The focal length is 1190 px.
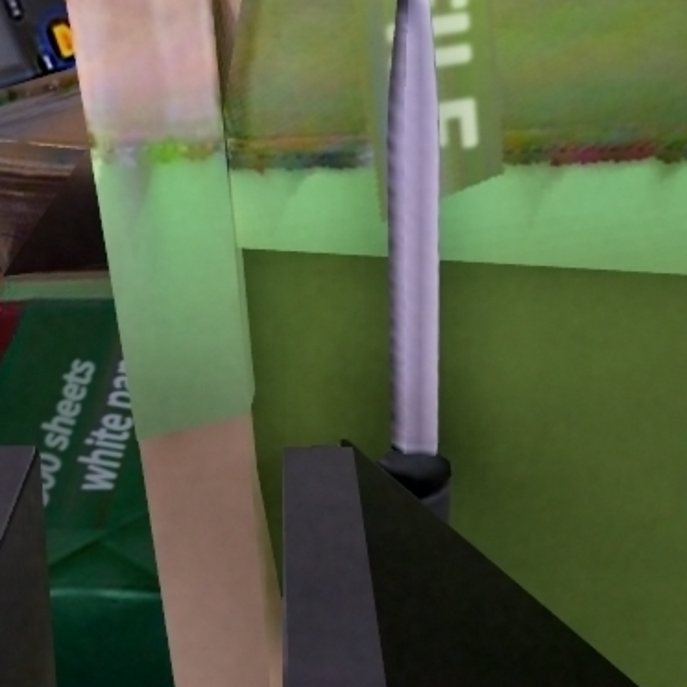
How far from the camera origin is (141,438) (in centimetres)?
17.4

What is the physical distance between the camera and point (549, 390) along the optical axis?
0.575 feet

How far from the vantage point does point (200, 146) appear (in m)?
0.15

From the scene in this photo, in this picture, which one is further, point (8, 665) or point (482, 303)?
point (482, 303)

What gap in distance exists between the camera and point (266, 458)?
0.600 feet

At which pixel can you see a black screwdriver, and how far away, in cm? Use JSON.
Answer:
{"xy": [418, 344], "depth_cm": 16.1}

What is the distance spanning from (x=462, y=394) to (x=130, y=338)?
0.161 ft

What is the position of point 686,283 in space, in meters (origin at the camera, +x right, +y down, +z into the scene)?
(0.047, -0.008, 0.165)

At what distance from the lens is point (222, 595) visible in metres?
0.19

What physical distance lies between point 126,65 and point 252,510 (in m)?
0.07

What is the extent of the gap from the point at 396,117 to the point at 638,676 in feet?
0.37

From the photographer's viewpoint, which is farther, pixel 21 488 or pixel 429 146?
pixel 429 146

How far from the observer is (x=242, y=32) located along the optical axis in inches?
5.60

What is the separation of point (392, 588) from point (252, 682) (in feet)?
0.41

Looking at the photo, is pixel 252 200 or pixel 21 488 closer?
pixel 21 488

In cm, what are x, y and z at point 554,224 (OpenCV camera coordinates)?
(2.7, -1.6, 15.6)

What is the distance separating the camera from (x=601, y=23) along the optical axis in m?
0.14

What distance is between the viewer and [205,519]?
0.18 metres
